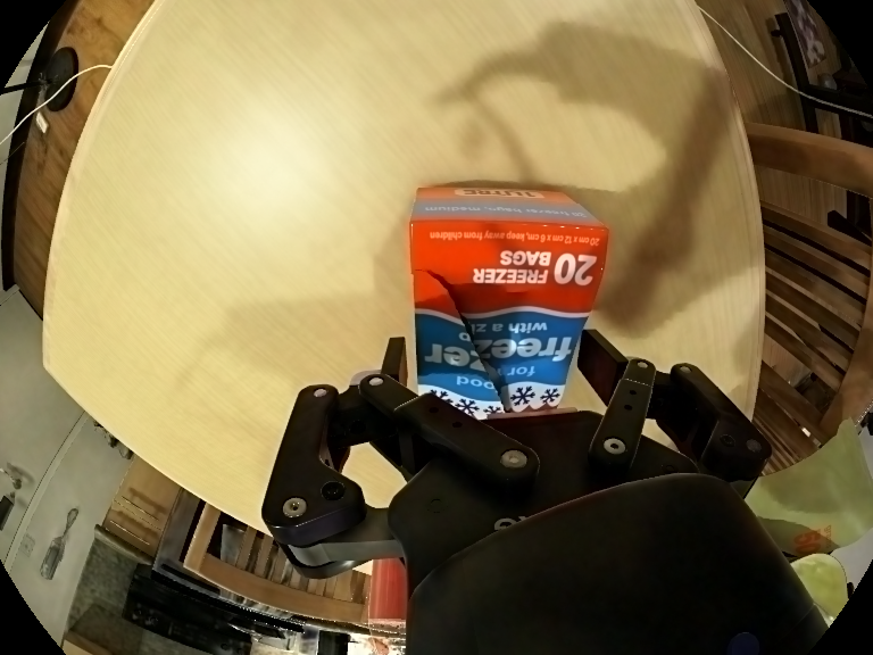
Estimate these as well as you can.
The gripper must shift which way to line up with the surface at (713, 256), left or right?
right
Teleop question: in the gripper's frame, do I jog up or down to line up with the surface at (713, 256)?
up
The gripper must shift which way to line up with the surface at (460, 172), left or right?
left
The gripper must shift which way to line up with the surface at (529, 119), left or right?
right
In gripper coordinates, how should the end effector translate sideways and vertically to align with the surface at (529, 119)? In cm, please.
right by 1.6 cm, up by 11.0 cm
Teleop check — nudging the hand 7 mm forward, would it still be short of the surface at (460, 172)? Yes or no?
yes
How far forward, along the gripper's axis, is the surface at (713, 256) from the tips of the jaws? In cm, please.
2.3 cm
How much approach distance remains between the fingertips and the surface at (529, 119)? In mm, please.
11 mm
